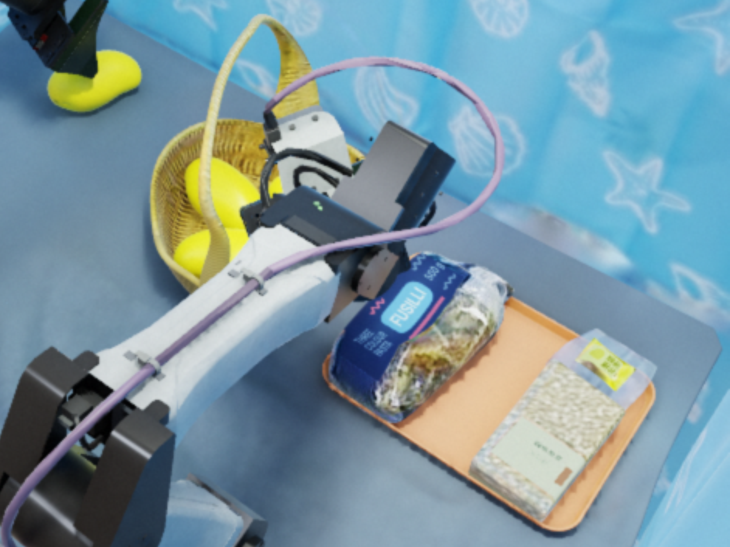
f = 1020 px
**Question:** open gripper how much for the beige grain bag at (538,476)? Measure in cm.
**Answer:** About 8.7 cm across.

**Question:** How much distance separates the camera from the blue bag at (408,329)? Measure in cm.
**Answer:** Its depth is about 101.9 cm.

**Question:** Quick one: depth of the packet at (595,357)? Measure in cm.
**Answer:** Approximately 102.5 cm.

